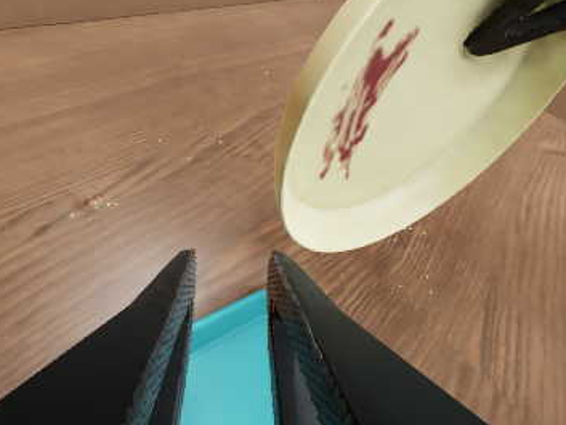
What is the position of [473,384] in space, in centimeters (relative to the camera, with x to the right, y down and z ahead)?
(12.5, 11.5, 28.6)

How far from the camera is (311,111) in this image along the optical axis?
0.492 feet

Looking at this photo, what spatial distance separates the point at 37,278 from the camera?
19.9 centimetres

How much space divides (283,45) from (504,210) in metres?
0.376

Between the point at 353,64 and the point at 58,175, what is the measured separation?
23.0 centimetres

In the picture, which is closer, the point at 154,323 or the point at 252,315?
the point at 154,323

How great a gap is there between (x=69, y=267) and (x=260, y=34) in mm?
485

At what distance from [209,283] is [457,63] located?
193 mm

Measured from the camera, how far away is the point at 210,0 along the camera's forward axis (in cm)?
54.7

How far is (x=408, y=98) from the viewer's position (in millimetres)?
180

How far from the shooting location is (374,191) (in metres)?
0.238

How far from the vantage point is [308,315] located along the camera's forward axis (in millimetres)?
67

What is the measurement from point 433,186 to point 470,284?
0.139 metres

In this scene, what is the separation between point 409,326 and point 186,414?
178mm

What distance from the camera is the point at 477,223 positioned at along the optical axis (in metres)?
0.422

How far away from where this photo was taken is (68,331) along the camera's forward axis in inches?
7.51

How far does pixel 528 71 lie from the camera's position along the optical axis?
0.223 meters

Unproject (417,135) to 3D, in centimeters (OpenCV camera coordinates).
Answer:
(7.2, -4.6, 21.3)

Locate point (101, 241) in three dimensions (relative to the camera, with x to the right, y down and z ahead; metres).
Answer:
(-0.129, 0.019, 0.231)
